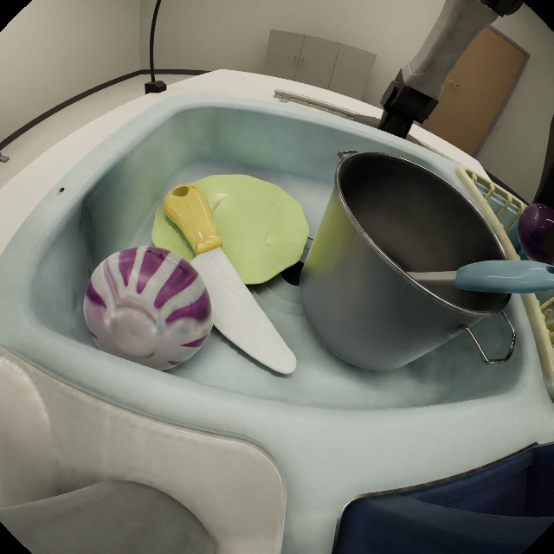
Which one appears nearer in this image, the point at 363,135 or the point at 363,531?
the point at 363,531

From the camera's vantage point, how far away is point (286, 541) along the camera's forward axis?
3.3 centimetres

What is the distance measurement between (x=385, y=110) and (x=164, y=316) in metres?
0.494

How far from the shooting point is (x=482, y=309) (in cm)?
8.9

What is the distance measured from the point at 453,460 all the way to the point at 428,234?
132 millimetres

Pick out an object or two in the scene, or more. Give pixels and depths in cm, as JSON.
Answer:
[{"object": "pot", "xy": [374, 252], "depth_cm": 7.4}, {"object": "knife", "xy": [222, 286], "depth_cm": 12.7}, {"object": "spoon", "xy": [535, 272], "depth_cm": 5.9}]

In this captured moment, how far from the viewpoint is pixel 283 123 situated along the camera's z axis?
15.7 centimetres

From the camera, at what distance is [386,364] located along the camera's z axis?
112mm

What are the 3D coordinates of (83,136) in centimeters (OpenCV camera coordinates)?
(-33.5, -24.3, 30.3)

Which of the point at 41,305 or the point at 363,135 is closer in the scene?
the point at 41,305

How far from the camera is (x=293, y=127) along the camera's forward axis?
15.9cm

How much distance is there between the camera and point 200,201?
14.6 cm

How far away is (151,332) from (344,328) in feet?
0.251

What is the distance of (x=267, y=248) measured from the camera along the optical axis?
0.153 meters

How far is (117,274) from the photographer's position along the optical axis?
0.251ft

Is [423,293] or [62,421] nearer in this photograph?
[62,421]

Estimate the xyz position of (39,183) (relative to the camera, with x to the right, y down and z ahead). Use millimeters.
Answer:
(-330, -131, 227)

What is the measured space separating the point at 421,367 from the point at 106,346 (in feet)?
0.526
